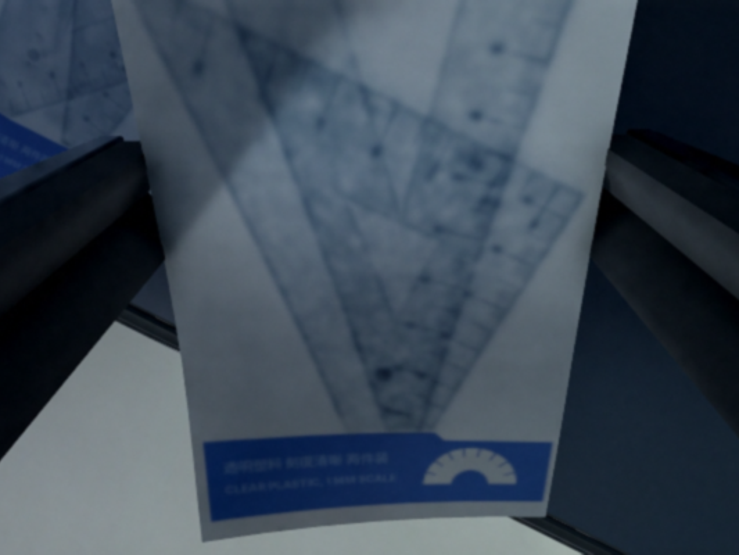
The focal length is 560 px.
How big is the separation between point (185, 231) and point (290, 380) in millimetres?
36

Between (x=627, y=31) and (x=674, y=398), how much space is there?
0.542 ft

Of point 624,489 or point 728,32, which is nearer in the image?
point 728,32

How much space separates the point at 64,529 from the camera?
1.58 m

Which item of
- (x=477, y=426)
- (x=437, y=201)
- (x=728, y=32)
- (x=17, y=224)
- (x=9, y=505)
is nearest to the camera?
(x=17, y=224)

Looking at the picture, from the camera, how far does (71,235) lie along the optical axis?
0.07 meters

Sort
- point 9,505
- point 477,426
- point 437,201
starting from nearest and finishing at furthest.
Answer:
point 437,201, point 477,426, point 9,505

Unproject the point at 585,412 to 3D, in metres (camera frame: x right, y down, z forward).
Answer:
(0.081, 0.051, 0.208)

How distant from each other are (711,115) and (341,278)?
14.3 cm

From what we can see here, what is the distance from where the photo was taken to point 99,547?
1.60m

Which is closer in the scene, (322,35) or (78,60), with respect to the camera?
(322,35)

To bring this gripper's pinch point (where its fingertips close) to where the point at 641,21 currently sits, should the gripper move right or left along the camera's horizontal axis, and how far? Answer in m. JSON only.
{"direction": "right", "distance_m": 0.081}

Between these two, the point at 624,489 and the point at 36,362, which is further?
the point at 624,489

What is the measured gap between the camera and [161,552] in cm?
159.4

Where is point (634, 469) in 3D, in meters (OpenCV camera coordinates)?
(0.103, 0.075, 0.215)

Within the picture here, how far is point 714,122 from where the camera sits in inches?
6.86

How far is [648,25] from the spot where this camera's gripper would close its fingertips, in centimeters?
11.1

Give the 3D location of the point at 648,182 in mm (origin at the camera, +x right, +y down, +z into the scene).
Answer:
(39, -13, 76)

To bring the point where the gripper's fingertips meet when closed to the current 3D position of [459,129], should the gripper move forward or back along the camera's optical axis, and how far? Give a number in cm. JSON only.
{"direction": "back", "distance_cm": 2.7}

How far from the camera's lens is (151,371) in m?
1.40

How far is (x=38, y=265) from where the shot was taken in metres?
0.07

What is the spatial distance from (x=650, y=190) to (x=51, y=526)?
6.259 ft

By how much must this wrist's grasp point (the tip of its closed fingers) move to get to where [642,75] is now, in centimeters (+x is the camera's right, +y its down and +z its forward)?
(8.3, -4.0, 5.5)

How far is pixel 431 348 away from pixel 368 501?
4.0cm

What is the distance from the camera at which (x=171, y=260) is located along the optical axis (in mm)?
101

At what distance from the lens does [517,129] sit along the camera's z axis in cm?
8.9

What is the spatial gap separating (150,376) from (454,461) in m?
1.42
